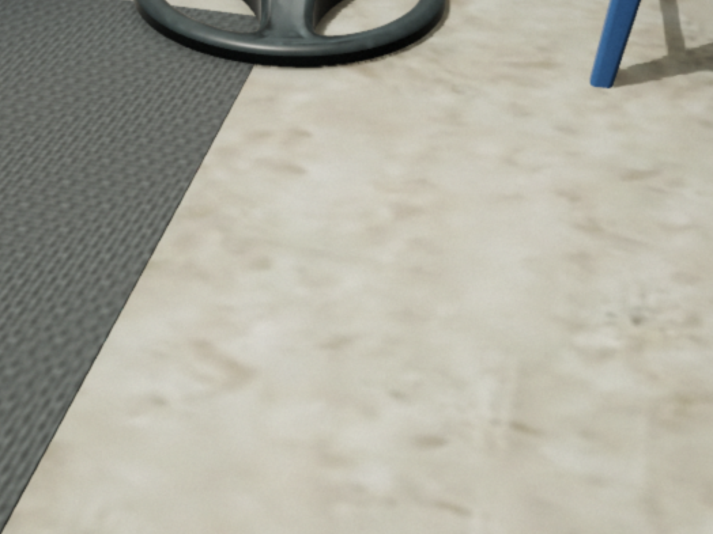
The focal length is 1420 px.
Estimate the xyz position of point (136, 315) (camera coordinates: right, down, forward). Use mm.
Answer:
(-217, 48, 1409)

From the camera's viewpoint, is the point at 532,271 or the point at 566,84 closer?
the point at 532,271

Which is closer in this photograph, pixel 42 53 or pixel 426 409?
pixel 426 409

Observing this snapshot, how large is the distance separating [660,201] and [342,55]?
469 mm

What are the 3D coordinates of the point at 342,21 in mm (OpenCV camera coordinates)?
(-20, -339, 1943)

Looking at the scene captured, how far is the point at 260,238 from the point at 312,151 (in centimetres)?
18.7

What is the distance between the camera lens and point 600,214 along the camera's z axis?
1.592 metres

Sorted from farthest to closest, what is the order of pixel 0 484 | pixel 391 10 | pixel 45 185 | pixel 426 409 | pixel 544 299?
1. pixel 391 10
2. pixel 45 185
3. pixel 544 299
4. pixel 426 409
5. pixel 0 484

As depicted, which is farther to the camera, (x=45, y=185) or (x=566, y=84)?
(x=566, y=84)

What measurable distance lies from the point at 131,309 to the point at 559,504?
473mm

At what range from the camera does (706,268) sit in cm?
151.7

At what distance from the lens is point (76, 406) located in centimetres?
130.0

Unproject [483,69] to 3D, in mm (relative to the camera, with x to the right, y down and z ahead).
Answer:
(167, -259, 1851)

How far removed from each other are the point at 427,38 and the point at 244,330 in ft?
2.198

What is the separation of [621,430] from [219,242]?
1.564 ft

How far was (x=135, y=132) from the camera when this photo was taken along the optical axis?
168.1 cm

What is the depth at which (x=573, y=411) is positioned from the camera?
1324 millimetres

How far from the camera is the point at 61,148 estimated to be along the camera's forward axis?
1647 millimetres

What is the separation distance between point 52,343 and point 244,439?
226mm

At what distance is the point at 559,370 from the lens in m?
1.370

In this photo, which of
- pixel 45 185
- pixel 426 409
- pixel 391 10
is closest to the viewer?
pixel 426 409

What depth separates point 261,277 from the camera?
1.468m

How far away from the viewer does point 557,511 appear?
1219 millimetres
